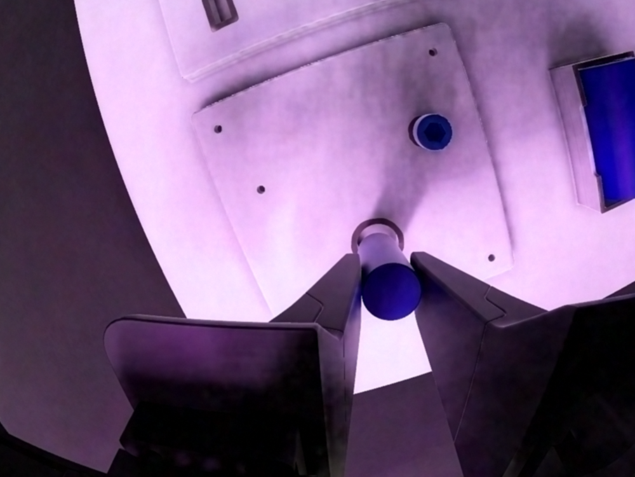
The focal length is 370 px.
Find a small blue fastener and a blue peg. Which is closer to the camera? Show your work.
Small blue fastener: at (426, 126), depth ≈ 12.0 cm
Blue peg: at (392, 273), depth ≈ 9.2 cm
Depths: 9.2 < 12.0
Answer: blue peg
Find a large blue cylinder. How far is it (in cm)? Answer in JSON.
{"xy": [607, 82], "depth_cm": 11.3}
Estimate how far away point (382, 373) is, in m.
0.17
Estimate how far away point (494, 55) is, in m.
0.14
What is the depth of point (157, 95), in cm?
14.2
